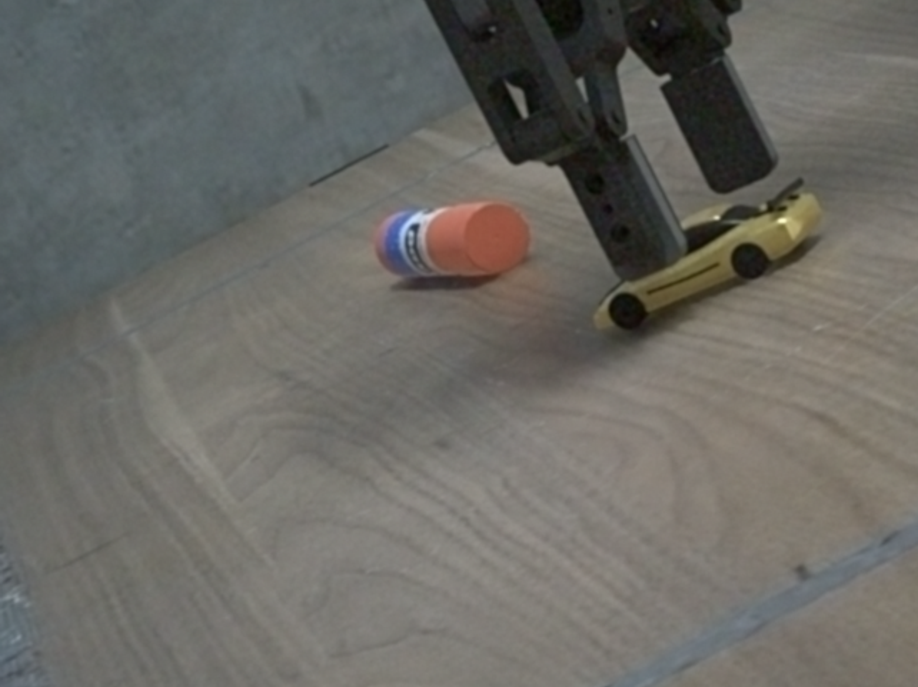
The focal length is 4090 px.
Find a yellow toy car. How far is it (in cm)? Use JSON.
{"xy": [741, 254], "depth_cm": 115.3}
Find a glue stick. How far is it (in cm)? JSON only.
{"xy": [413, 247], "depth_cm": 146.4}
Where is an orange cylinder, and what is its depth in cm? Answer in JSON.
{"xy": [498, 232], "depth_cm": 140.9}
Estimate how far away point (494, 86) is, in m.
1.117
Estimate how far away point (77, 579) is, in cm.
122.9
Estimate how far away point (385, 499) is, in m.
1.107
